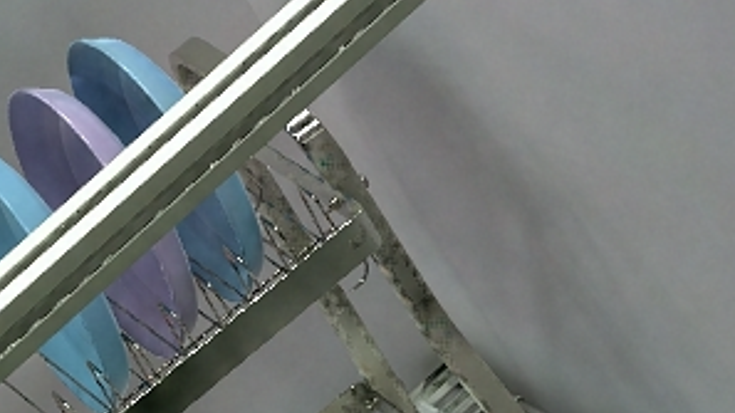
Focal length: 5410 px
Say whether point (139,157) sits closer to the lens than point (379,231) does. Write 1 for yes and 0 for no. 1
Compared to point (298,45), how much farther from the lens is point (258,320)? 0.99 metres.
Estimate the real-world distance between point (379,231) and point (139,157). 1.08 metres.
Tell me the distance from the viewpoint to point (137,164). 2.42 metres.
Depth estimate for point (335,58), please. 2.43 metres.
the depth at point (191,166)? 2.42 metres.
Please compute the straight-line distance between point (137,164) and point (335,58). 0.10 metres.
